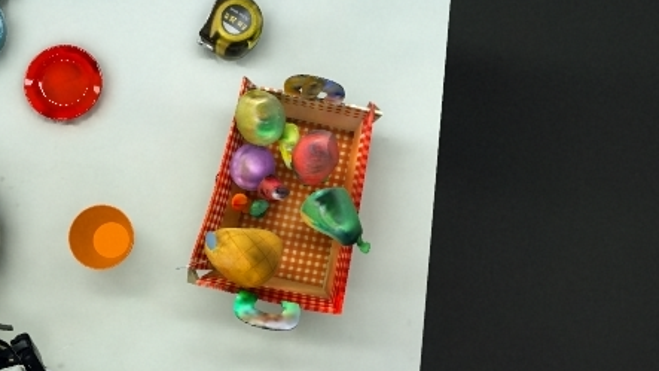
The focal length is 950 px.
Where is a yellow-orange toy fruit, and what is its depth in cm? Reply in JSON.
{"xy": [252, 255], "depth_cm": 109.6}
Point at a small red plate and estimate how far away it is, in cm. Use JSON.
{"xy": [72, 90], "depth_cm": 125.0}
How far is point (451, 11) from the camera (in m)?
2.13
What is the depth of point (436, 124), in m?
1.30
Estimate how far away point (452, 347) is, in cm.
201.6
